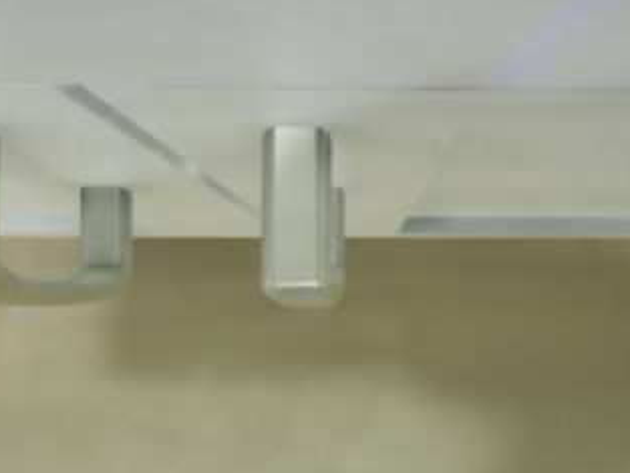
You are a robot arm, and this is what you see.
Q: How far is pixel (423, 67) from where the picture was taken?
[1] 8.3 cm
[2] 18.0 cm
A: 2
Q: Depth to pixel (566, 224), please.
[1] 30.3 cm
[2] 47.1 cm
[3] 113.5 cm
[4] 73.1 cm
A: 4
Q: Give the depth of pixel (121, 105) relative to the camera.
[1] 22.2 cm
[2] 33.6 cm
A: 1
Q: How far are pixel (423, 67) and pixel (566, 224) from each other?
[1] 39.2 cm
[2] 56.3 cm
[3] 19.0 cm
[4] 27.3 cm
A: 2
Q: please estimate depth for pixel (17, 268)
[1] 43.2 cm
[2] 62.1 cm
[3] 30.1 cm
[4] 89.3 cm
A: 4
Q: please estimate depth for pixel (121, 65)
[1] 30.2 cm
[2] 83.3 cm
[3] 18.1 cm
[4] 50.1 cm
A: 3
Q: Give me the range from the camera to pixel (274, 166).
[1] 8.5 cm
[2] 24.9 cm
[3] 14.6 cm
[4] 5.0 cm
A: 2
